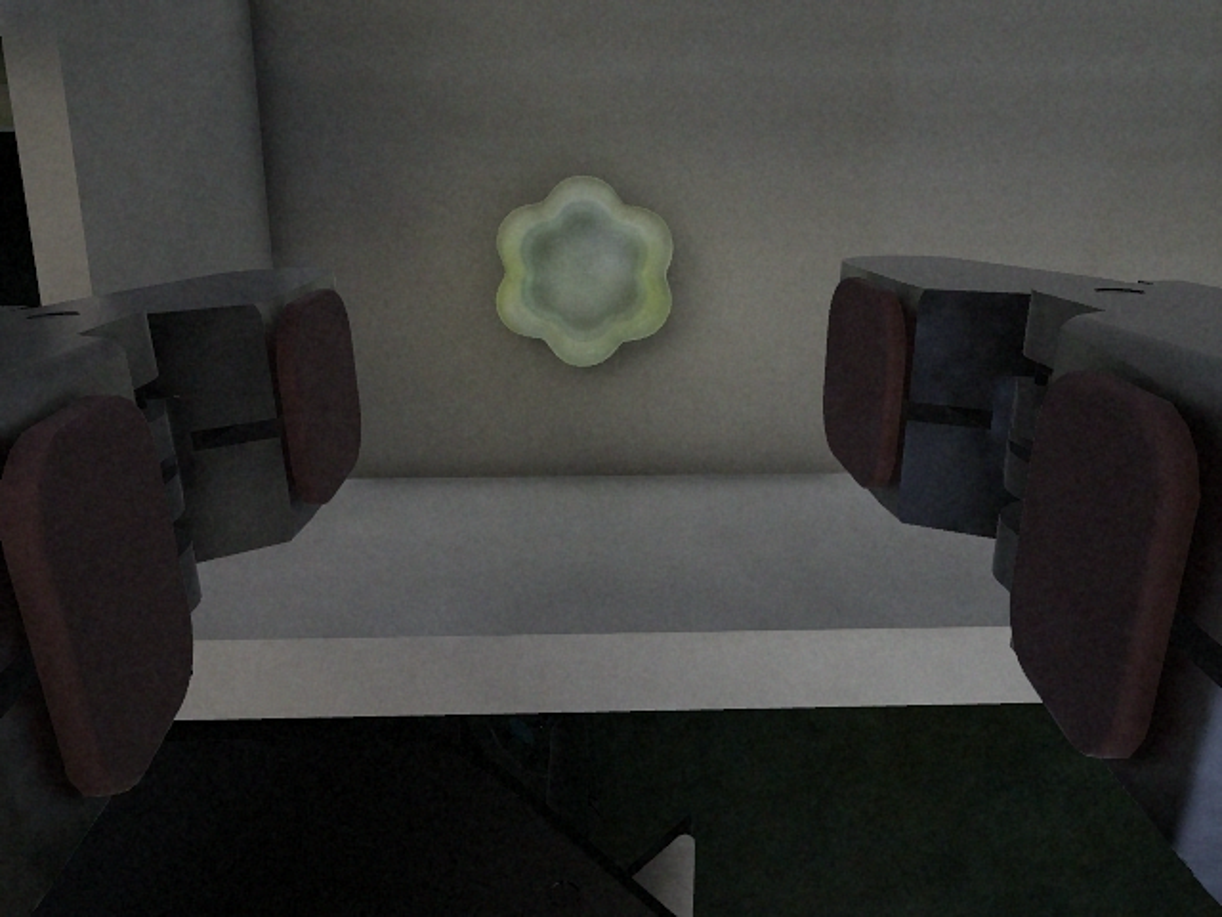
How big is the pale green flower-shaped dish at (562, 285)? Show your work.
Real span ≈ 5.1 cm
Opposite edges: (584, 175), (584, 366)
Span in pixels = 366 - 175 = 191 px
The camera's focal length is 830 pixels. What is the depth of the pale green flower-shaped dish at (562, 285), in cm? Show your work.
Distance = focal length · real span / span in pixels = 830 · 5.1 / 191 = 22.2 cm
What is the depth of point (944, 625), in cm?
15.6
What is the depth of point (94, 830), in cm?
32.1
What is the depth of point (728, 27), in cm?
24.5
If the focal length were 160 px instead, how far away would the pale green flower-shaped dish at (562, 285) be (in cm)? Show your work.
Distance = focal length · real span / span in pixels = 160 · 5.1 / 191 = 4.3 cm
